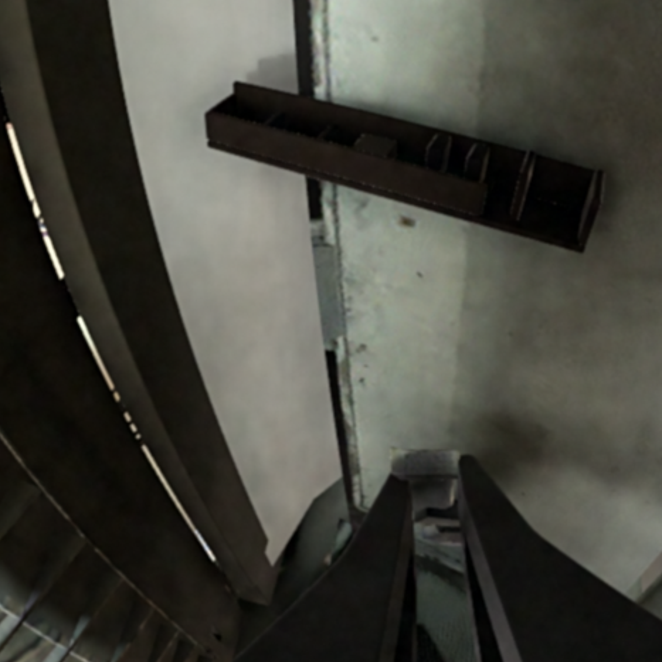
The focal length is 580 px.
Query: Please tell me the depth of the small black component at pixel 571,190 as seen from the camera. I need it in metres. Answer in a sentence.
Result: The distance from the camera to the small black component at pixel 571,190 is 0.079 meters.
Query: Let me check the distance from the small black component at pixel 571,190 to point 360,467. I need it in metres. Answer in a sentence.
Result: The actual distance between the small black component at pixel 571,190 and point 360,467 is close to 0.113 meters.
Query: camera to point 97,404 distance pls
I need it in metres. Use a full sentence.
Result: The distance between the camera and point 97,404 comes out to 0.101 meters.
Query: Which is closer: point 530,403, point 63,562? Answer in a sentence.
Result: Point 530,403 and point 63,562 differ in depth, and the closer of them is point 63,562.
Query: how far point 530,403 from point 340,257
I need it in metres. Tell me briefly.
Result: From point 530,403 to point 340,257 it is 0.051 meters.
